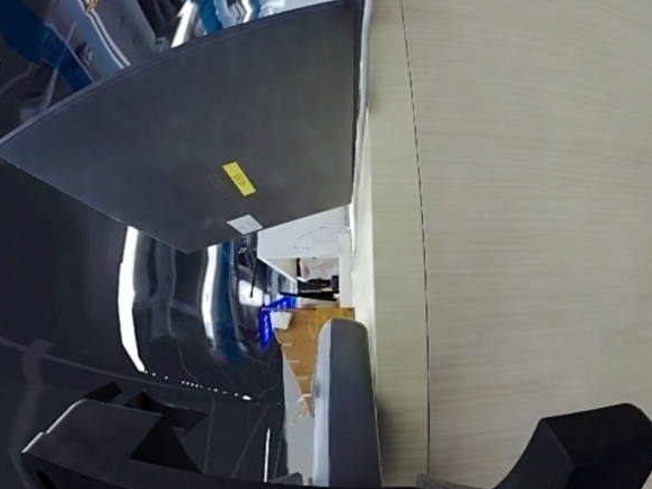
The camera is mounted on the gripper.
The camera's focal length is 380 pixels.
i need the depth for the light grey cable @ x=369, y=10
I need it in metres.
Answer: 0.151 m
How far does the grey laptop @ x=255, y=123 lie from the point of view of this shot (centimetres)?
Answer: 26.6 cm
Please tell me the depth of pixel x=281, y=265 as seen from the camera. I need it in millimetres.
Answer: 1270 mm
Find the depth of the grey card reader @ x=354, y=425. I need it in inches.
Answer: 5.7 in
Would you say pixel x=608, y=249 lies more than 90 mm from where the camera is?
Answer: yep
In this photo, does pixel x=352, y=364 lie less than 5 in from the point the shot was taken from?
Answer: nope
